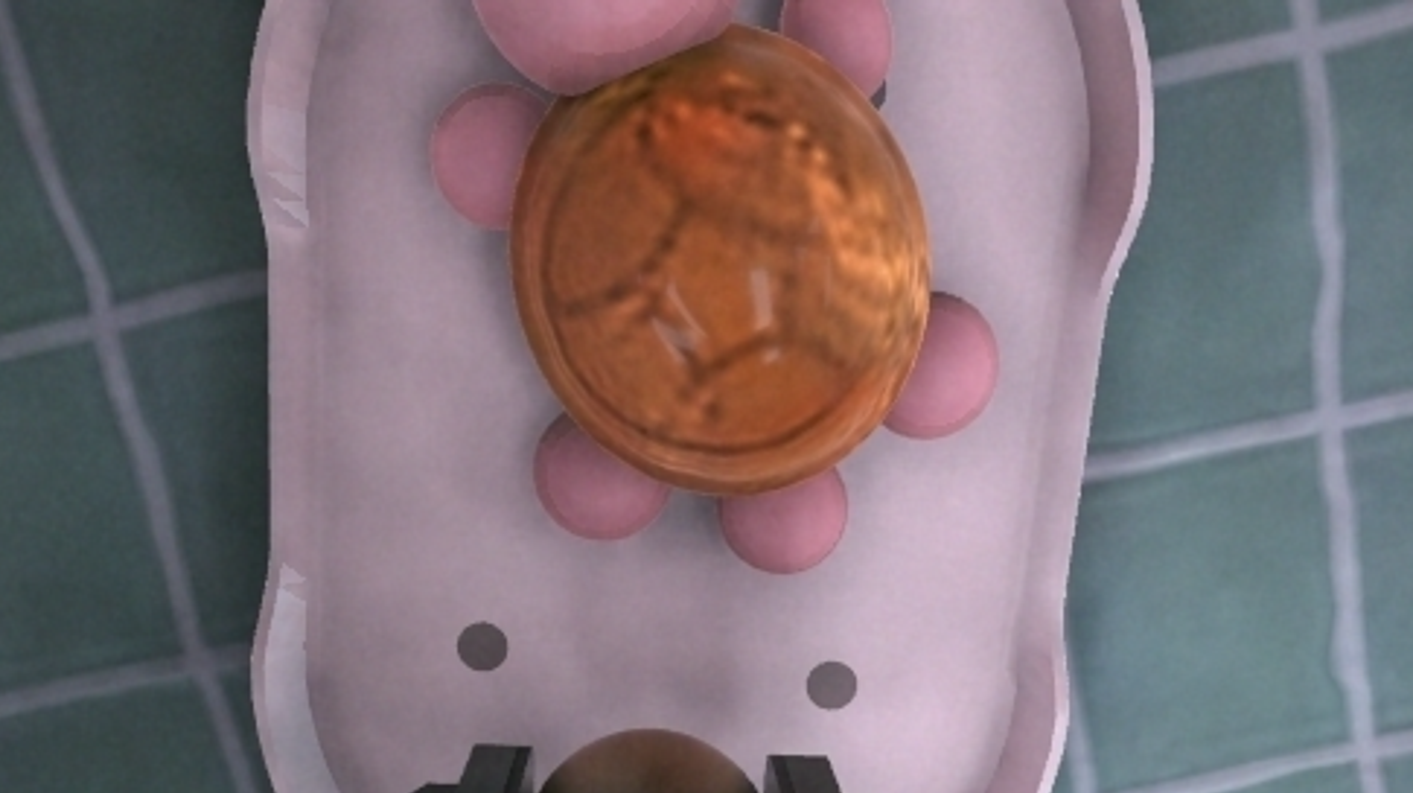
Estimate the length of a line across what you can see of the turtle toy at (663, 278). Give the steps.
Real span ≈ 4.7 cm
Edges: (522, 324), (920, 195)
Apparent span = √((920 - 522)² + (324 - 195)²) = 418 px
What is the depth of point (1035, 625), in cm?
17.3
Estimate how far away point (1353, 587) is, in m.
0.180
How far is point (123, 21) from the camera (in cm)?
16.5
